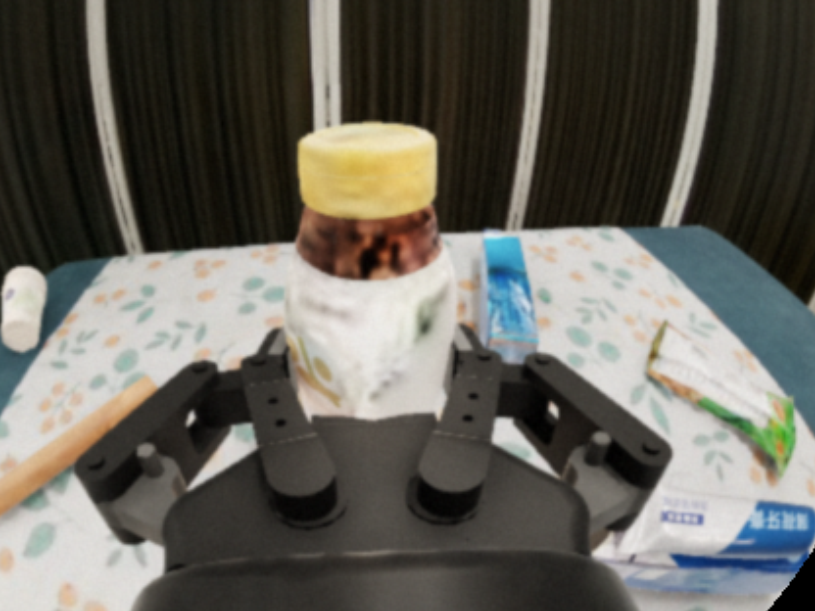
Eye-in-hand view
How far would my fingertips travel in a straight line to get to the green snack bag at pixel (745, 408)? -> 384 mm
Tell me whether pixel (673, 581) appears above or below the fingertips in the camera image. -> below
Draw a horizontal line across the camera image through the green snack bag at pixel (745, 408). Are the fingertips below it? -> no
